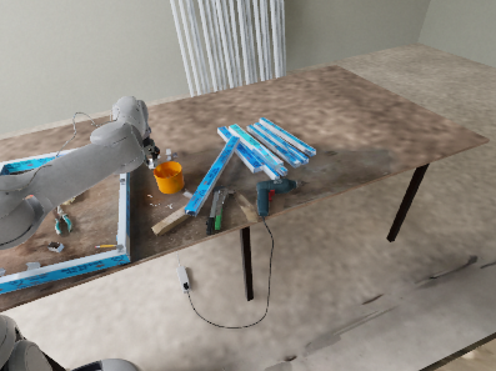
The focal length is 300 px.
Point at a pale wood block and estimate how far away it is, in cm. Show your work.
Pixel: (165, 227)
Endpoints: (153, 233), (184, 212)
Size in the image = √((184 − 153)² + (233 − 212)²) = 37 px
Real size ≈ 13.6 cm
Distance = focal length × real size / size in the image = 300 × 13.6 / 37 = 110.3 cm
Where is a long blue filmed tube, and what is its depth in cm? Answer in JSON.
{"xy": [229, 148], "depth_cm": 141.7}
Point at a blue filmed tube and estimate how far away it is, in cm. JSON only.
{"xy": [311, 153], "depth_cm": 143.1}
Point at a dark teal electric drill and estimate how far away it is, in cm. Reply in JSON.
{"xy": [264, 191], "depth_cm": 118.2}
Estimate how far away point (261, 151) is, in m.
1.377
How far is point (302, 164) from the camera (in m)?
1.369
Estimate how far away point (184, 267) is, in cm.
193.0
